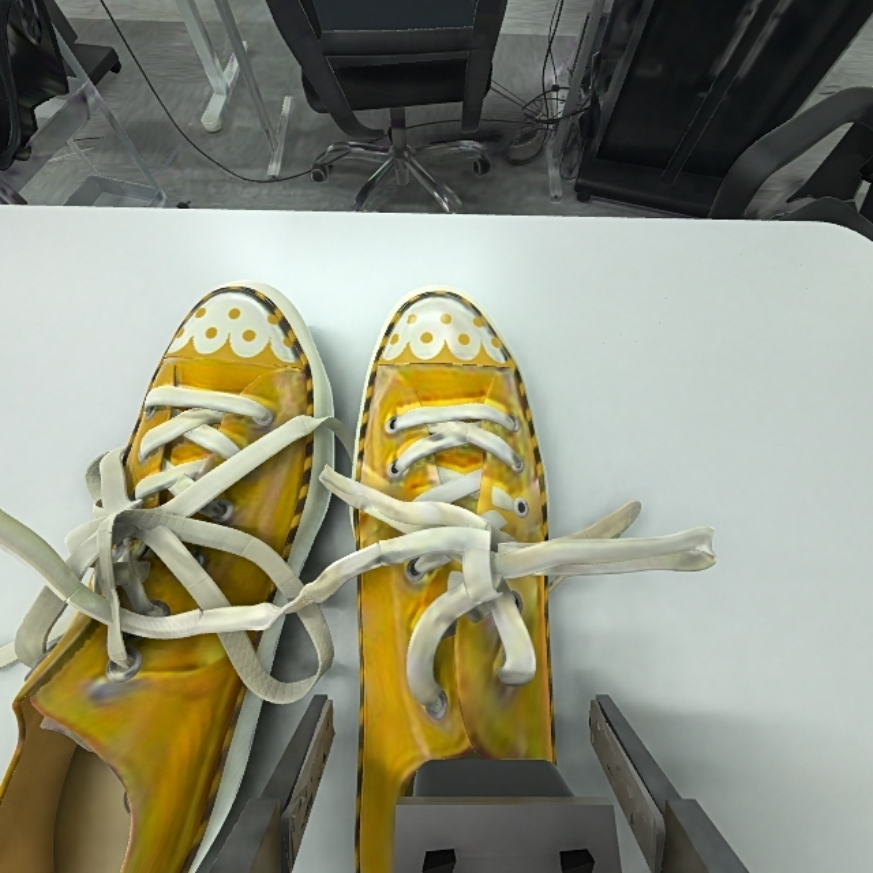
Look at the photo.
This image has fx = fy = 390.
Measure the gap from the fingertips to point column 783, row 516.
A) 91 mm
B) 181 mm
B)
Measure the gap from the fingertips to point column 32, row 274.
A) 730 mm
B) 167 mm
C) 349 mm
C)
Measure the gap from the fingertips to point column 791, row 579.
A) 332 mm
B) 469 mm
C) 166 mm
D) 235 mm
C)
